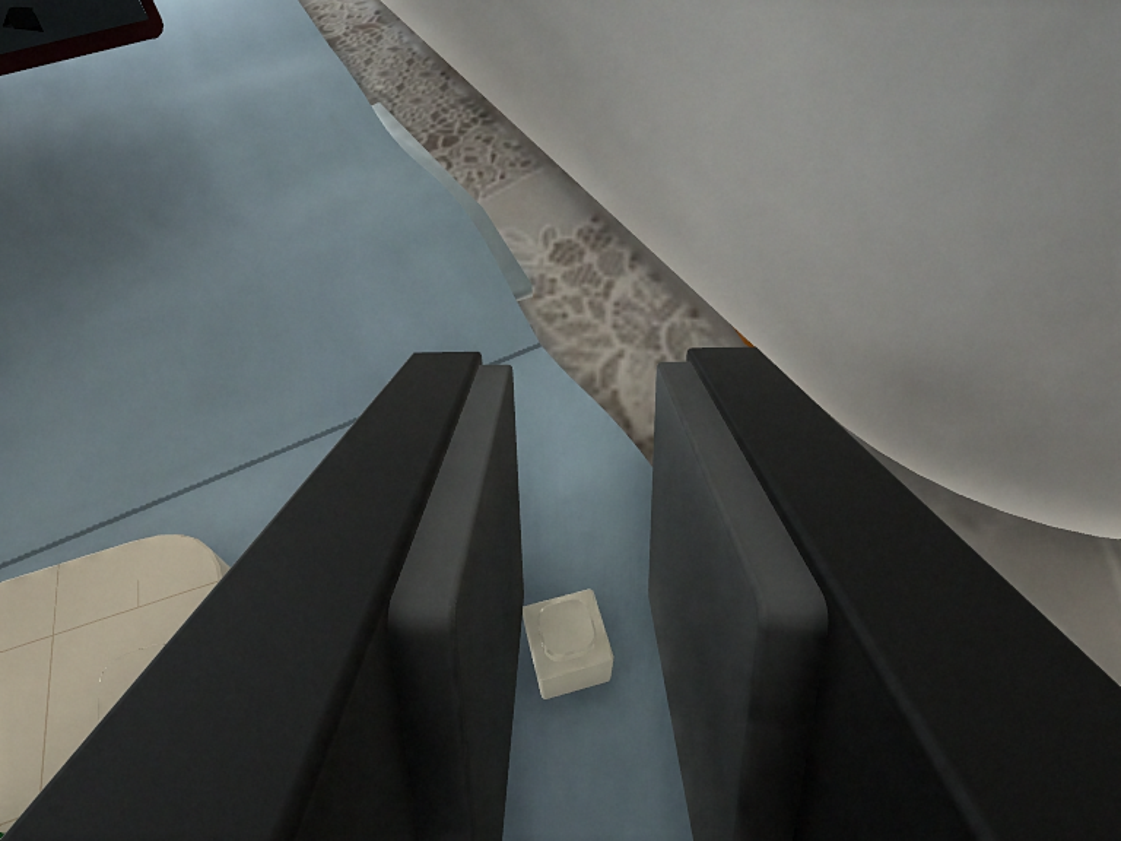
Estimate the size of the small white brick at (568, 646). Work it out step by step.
Real size ~ 1.1 cm
Edges: (556, 597), (580, 689)
Apparent size = sqrt((580 - 556)**2 + (689 - 597)**2) = 95 px
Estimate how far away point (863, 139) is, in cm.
6.2
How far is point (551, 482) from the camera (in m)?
0.09
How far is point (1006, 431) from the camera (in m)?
0.07
